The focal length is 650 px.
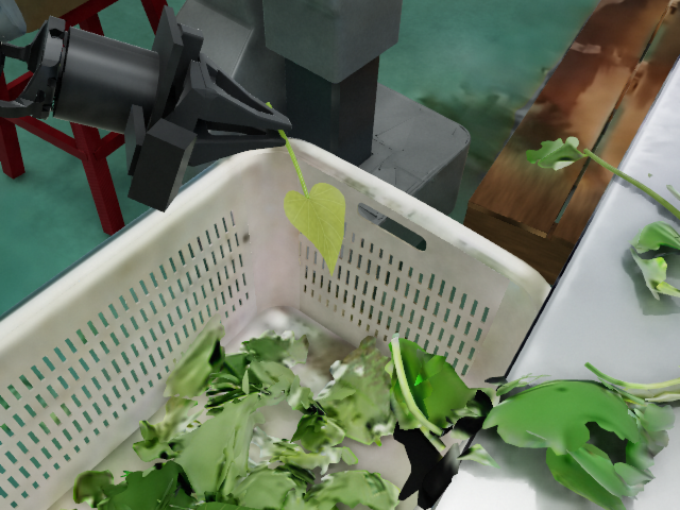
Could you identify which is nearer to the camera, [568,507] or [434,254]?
[568,507]

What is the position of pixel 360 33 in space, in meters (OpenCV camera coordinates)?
(0.031, -0.333, 0.981)

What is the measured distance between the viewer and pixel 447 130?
1.32 metres

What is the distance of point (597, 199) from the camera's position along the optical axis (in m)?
1.36

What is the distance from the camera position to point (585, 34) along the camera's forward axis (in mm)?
1764

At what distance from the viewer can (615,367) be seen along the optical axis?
363 mm

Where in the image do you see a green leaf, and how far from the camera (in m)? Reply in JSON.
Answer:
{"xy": [312, 210], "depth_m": 0.471}

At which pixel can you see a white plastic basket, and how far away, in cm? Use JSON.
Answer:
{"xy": [68, 300], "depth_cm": 66.0}

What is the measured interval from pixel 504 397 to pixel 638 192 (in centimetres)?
19.8

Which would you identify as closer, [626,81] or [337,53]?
[337,53]

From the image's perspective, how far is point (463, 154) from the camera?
4.255 feet

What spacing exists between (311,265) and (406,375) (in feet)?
1.84

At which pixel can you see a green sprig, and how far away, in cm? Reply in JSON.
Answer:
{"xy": [551, 403], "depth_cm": 32.1}

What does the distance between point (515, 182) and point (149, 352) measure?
88.4 centimetres

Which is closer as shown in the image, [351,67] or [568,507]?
[568,507]

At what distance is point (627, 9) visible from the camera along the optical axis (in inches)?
73.21

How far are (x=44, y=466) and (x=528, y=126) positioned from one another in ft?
3.97

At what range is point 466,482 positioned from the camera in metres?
0.32

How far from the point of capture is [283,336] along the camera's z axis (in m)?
0.95

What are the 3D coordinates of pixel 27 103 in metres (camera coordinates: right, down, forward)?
(-0.179, -0.087, 0.373)
